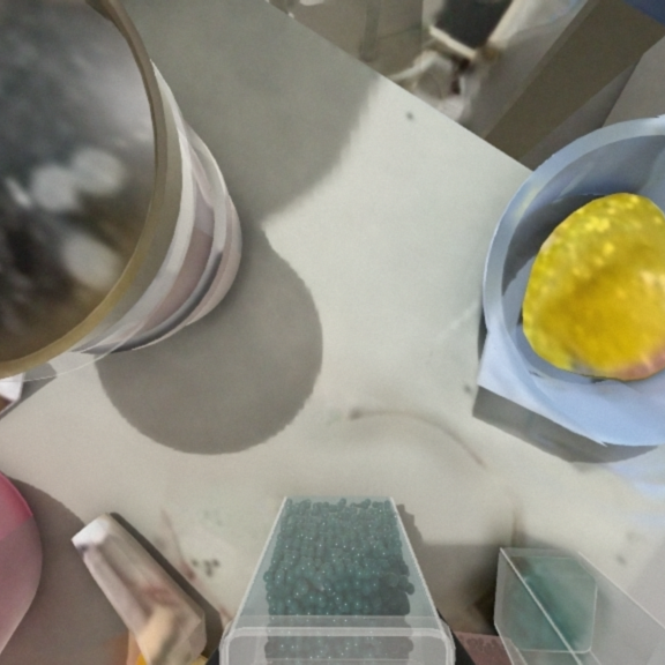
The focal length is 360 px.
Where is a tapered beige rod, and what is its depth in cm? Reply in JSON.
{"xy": [172, 632], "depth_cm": 15.8}
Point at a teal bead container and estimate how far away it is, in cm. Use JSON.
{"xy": [373, 574], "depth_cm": 9.7}
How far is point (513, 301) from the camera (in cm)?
17.2
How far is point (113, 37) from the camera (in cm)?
8.5
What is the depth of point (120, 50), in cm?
8.5
